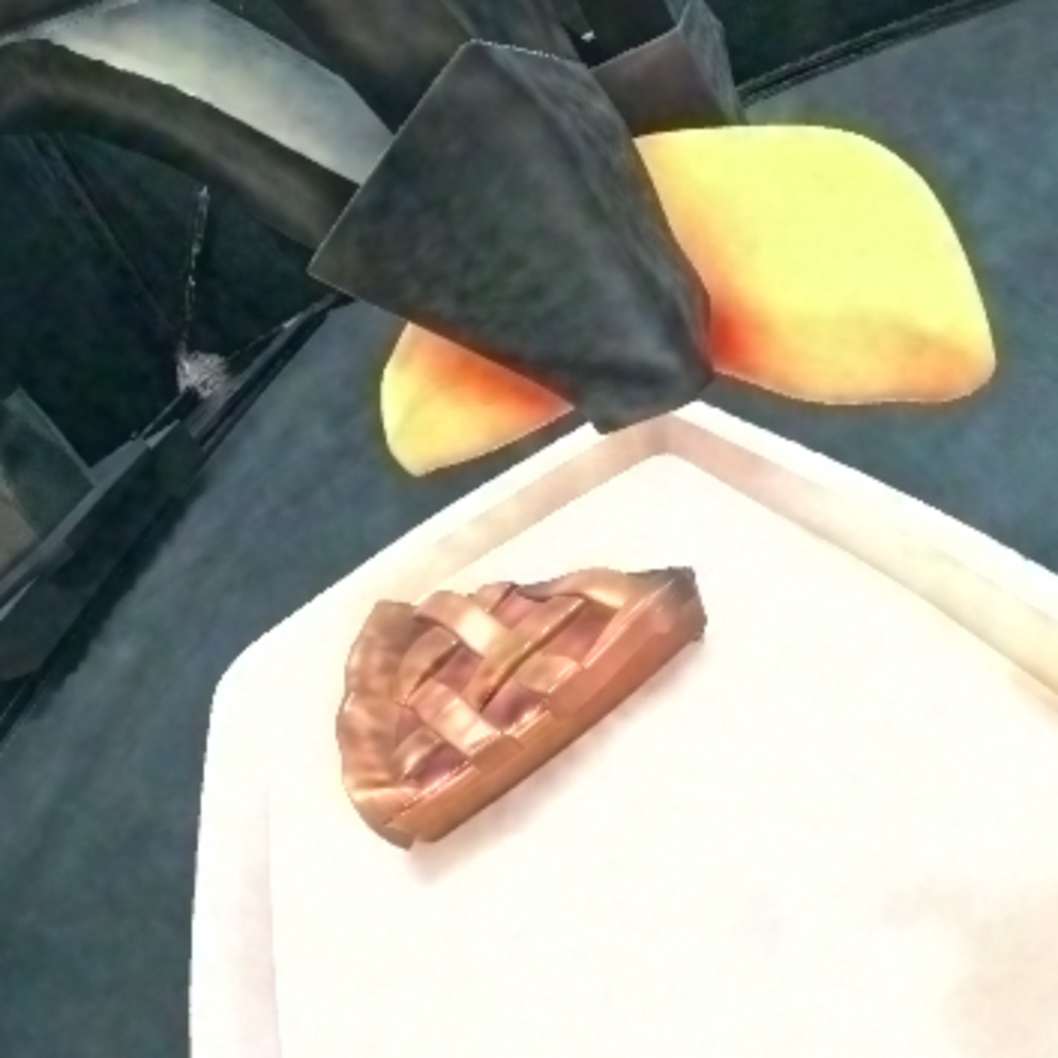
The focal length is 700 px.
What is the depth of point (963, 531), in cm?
8.9
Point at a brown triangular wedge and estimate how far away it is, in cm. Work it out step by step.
Location: (487, 708)
Edges: (341, 773), (612, 569)
Size in pixels = √((612 − 341)² + (773 − 569)²) = 339 px
Actual size ≈ 5.8 cm
Depth = focal length × actual size ÷ size in pixels = 700 × 5.8 ÷ 339 = 12.0 cm
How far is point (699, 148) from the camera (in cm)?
6.0
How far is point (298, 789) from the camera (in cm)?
14.0
